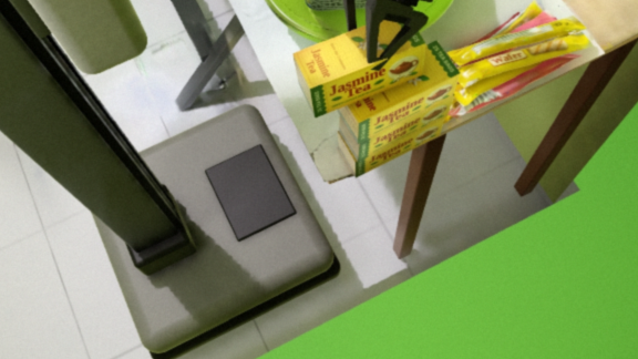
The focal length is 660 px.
3D distance between the yellow wrapped wafer at column 504, row 60 and the tea box at column 347, row 67: 0.31 meters
range the spot at column 125, row 208 to the spot at column 242, row 305: 0.38 meters
viewer distance to the tea box at column 347, row 67: 0.72 meters
estimated depth of the yellow wrapped wafer at column 504, row 60: 0.92 meters
the spot at column 372, row 34 depth: 0.69 meters
straight-line distance the spot at column 153, row 330 to the spot at column 372, row 34: 0.97 meters
